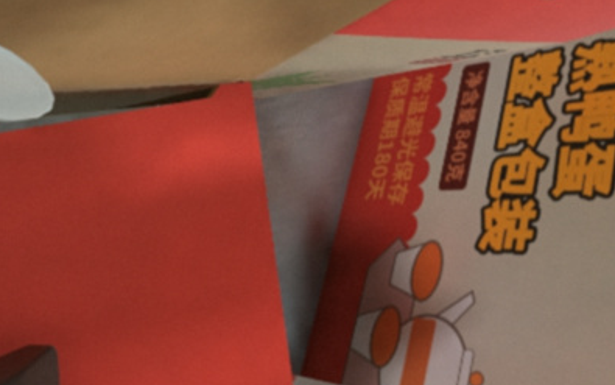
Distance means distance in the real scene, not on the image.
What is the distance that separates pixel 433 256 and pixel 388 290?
37 mm

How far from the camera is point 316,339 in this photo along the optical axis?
18.62 inches

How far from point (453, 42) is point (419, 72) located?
30.4 centimetres

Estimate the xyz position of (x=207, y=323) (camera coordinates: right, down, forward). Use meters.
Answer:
(-0.020, 0.026, 0.140)

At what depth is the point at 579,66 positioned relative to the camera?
0.424 meters

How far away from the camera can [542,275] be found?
0.387 m

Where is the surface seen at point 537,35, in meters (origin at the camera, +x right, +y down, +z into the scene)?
(0.072, -0.049, 0.223)

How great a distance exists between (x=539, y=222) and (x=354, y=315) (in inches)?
5.23

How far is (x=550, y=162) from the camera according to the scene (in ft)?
1.348

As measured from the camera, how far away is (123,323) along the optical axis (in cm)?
12.6

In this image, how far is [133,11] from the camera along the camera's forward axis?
0.305 ft

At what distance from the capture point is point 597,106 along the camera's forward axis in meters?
0.406

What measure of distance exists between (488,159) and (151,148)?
13.37 inches

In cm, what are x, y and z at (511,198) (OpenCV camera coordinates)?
(12.0, 0.4, 41.8)

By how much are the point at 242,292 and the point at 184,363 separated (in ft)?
0.065

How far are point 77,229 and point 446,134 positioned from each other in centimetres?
37.7

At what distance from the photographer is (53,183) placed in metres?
0.117

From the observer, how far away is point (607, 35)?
420 millimetres
